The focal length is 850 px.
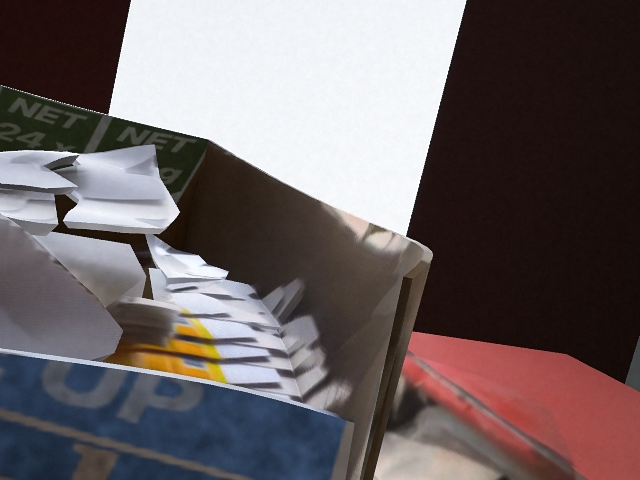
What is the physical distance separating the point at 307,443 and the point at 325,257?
25.2 cm

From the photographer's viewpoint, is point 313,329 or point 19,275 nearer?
point 19,275

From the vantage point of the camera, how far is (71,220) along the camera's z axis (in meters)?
0.425

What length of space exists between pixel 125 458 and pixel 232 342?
242 mm

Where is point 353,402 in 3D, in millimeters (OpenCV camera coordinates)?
(16, 77, 402)

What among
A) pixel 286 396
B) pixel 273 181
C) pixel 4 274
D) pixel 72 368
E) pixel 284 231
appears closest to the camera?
pixel 72 368

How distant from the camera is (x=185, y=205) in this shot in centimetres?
77.5

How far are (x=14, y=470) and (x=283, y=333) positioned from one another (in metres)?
0.302

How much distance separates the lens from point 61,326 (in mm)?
351

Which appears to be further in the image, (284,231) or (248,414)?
(284,231)

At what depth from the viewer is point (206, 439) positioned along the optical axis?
0.279 meters

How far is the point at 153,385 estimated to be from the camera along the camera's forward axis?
26.8 centimetres

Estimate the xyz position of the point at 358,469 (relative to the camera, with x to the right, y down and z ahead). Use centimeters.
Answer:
(1.6, 9.5, 35.2)

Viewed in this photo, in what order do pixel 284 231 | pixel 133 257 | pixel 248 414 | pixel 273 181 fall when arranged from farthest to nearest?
1. pixel 273 181
2. pixel 284 231
3. pixel 133 257
4. pixel 248 414

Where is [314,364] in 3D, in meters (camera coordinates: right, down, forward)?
(-0.003, 0.071, 0.483)

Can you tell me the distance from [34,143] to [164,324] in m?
0.348

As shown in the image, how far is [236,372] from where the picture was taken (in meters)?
0.483

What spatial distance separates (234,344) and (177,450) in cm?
23.5

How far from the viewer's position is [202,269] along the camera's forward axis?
642 mm

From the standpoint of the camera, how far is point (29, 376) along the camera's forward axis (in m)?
0.254

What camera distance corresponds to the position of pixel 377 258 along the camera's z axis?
45.2cm

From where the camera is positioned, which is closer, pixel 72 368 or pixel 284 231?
pixel 72 368

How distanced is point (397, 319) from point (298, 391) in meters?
0.187
